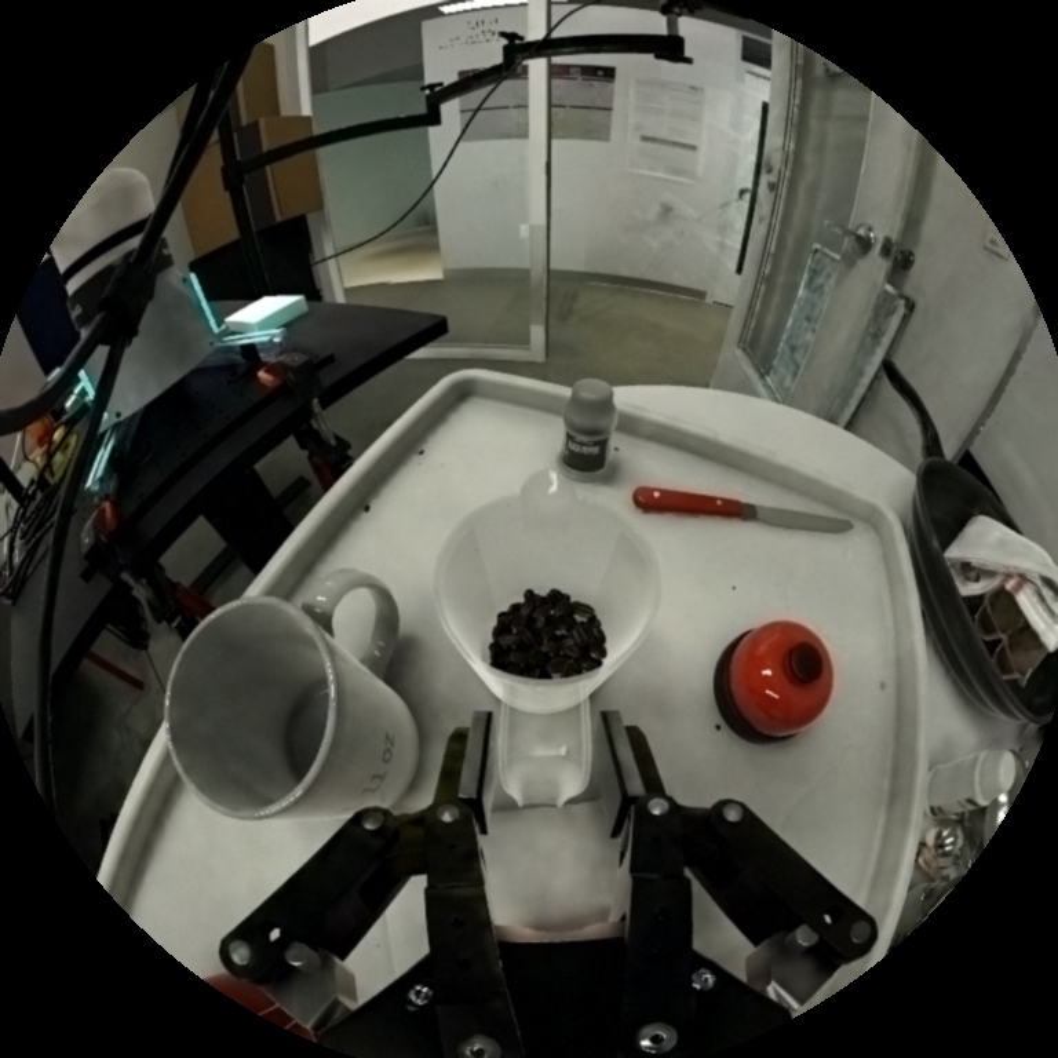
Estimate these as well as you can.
From the image, the width of the small grey container is estimated at 3.4 cm.
Comparing how far the small grey container and the mug at <233, 679> are from the camera, the farther is the small grey container.
The clear cup at <580, 543> lies at roughly 17.6 cm from the camera.
